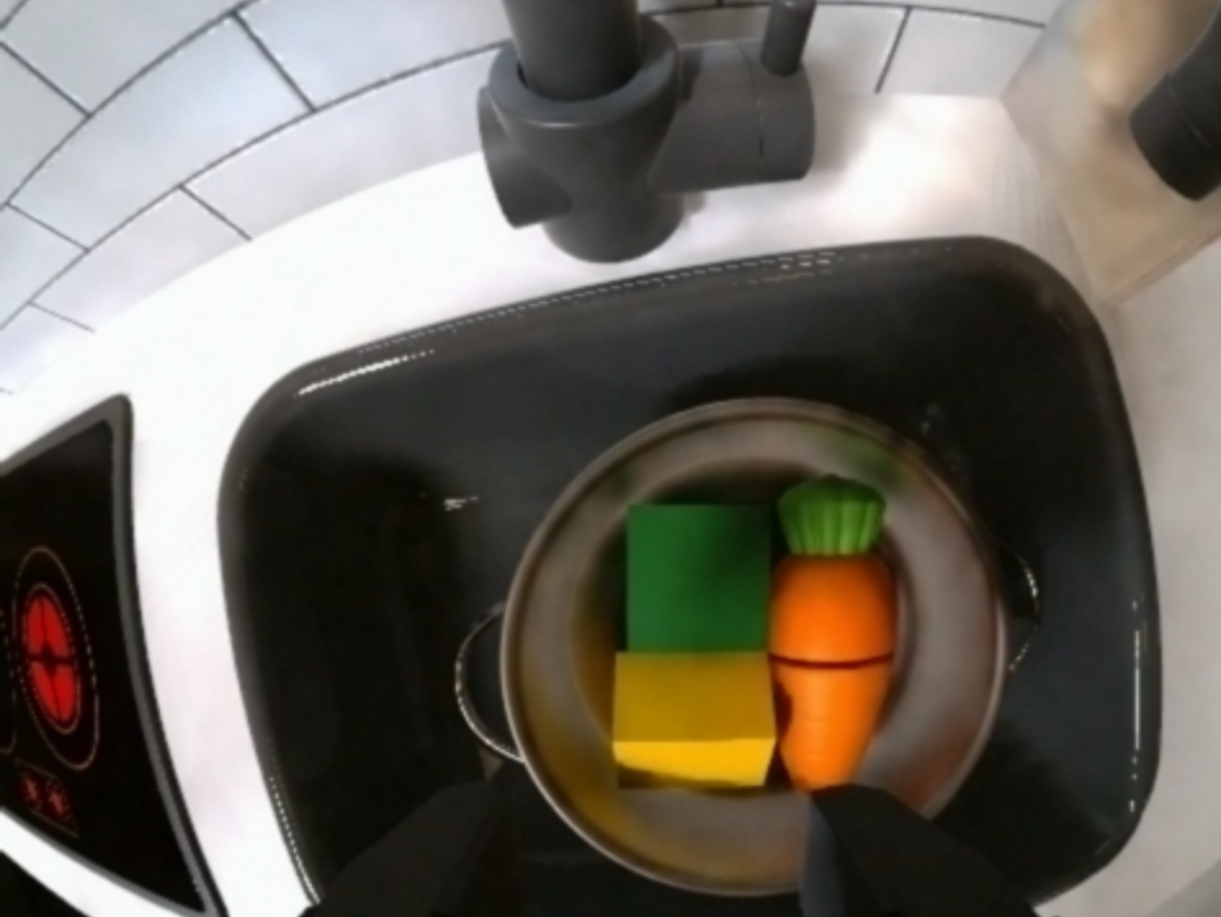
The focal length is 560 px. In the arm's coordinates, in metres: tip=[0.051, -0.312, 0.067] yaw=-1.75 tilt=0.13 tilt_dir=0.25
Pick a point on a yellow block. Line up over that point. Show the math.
Yellow block: pixel (722, 743)
Going straight down, the gripper lands at: (672, 750)
Offset right in the picture: about 0.012 m
Offset up in the picture: about 0.002 m
Picture right, in the arm's axes = (cos(yaw), sin(yaw)) = (cos(-1.75), sin(-1.75)) = (-0.178, -0.984)
Picture up, in the arm's axes = (-sin(yaw), cos(yaw)) = (0.984, -0.178)
Move = offset right * picture right + offset up * picture up = 0.012 * (-0.178, -0.984) + 0.002 * (0.984, -0.178) = (0.000, -0.012) m
Target = tip + move = (0.051, -0.312) + (0.000, -0.012) = (0.051, -0.324) m
Distance to move = sqrt(0.000^2 + (-0.012)^2) = 0.012 m
Lined up before the move (within 0.02 m)? 0.012 < 0.02, so yes
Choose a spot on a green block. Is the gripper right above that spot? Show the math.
Green block: pixel (701, 547)
Going straight down, the gripper lands at: (672, 750)
Offset right in the picture: about 0.007 m
Offset up in the picture: about 0.050 m
Picture right, in the arm's axes = (cos(yaw), sin(yaw)) = (cos(-1.75), sin(-1.75)) = (-0.178, -0.984)
Picture up, in the arm's axes = (-sin(yaw), cos(yaw)) = (0.984, -0.178)
Move = offset right * picture right + offset up * picture up = 0.007 * (-0.178, -0.984) + 0.050 * (0.984, -0.178) = (0.048, -0.016) m
Target = tip + move = (0.051, -0.312) + (0.048, -0.016) = (0.099, -0.328) m
Distance to move = sqrt(0.048^2 + (-0.016)^2) = 0.051 m
Lined up (within 0.02 m)? 0.051 >= 0.02, so no
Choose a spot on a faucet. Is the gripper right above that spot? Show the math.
Faucet: pixel (601, 197)
Going straight down, the gripper lands at: (672, 750)
Offset right in the picture: about -0.012 m
Offset up in the picture: about 0.116 m
Picture right, in the arm's axes = (cos(yaw), sin(yaw)) = (cos(-1.75), sin(-1.75)) = (-0.178, -0.984)
Picture up, in the arm's axes = (-sin(yaw), cos(yaw)) = (0.984, -0.178)
Move = offset right * picture right + offset up * picture up = -0.012 * (-0.178, -0.984) + 0.116 * (0.984, -0.178) = (0.116, -0.009) m
Target = tip + move = (0.051, -0.312) + (0.116, -0.009) = (0.167, -0.321) m
Distance to move = sqrt(0.116^2 + (-0.009)^2) = 0.116 m
Lined up (within 0.02 m)? 0.116 >= 0.02, so no
